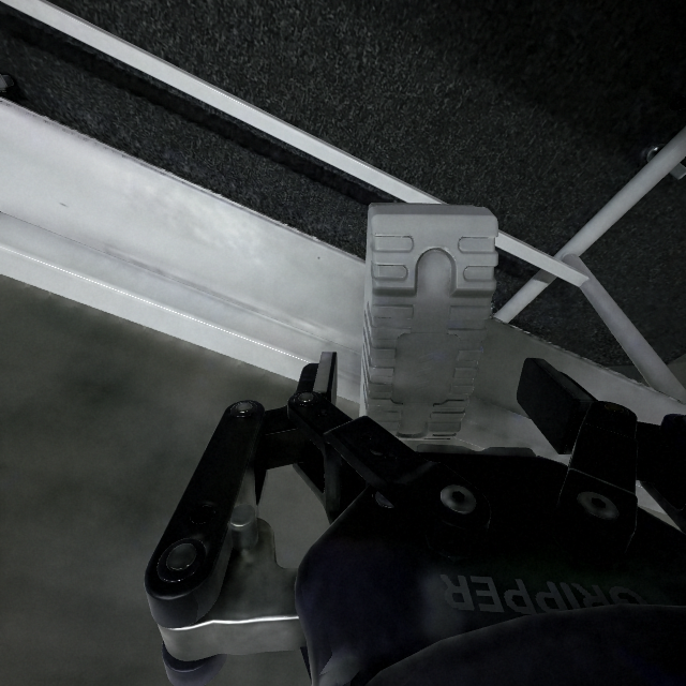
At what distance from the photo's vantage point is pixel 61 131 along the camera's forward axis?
0.18 meters

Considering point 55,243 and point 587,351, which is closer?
point 55,243

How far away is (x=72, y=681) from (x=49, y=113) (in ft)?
3.38

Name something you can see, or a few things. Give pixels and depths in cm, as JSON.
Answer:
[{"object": "eraser", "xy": [431, 316], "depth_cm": 15.5}]

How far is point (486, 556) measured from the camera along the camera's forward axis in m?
0.06

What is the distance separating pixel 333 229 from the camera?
892mm

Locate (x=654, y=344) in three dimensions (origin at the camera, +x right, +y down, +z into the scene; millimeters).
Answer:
(905, 5, 1017)

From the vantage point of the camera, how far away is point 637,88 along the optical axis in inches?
25.46

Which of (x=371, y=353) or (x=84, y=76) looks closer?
(x=371, y=353)

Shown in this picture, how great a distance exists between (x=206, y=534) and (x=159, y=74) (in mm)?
694

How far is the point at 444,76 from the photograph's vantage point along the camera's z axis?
666 mm

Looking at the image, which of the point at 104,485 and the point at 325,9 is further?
the point at 325,9

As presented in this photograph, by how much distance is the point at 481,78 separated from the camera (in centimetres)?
66.2

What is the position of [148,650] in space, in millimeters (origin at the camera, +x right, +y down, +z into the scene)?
(-179, 282, 322)

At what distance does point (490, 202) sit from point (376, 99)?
335 mm

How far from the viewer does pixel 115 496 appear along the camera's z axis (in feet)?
1.28

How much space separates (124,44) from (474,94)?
0.60 metres

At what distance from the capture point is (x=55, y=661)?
0.30 m
